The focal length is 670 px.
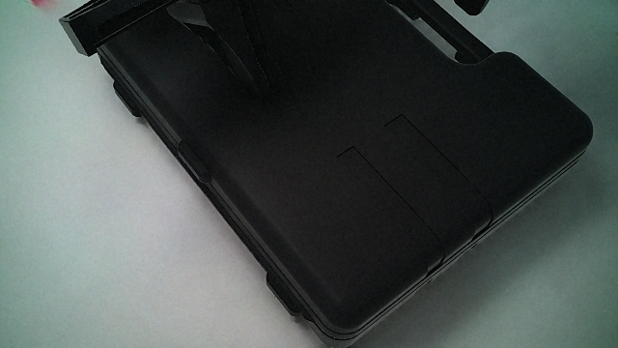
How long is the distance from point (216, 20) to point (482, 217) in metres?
0.183

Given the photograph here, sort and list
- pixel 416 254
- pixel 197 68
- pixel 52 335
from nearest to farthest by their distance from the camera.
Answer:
1. pixel 416 254
2. pixel 52 335
3. pixel 197 68

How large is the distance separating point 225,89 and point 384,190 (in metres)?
0.115

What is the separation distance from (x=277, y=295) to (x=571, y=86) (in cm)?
27.7

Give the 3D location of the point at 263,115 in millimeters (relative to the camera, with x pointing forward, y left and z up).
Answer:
(398, 27, 35)

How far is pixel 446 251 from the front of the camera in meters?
0.369

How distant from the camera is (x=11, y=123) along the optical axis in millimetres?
454

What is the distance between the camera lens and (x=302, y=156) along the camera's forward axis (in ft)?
1.262

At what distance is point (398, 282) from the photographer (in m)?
0.354

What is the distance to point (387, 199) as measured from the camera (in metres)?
0.375

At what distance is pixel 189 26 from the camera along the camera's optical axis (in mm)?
380

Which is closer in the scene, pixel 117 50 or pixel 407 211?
pixel 407 211

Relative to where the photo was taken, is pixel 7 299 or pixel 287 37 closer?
pixel 7 299

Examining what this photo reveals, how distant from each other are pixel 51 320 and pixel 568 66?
1.326 ft

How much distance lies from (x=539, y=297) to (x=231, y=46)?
0.240 meters

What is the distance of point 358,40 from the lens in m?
0.432

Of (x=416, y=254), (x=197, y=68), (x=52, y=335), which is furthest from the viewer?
(x=197, y=68)

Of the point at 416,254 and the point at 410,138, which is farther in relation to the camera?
the point at 410,138

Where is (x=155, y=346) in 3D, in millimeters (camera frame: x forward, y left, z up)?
(383, 88, -99)

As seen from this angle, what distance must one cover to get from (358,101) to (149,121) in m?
0.134

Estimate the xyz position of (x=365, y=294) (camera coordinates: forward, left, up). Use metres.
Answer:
(0.346, -0.029, -0.062)

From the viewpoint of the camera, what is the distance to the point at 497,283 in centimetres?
41.5

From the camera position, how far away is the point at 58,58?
484mm
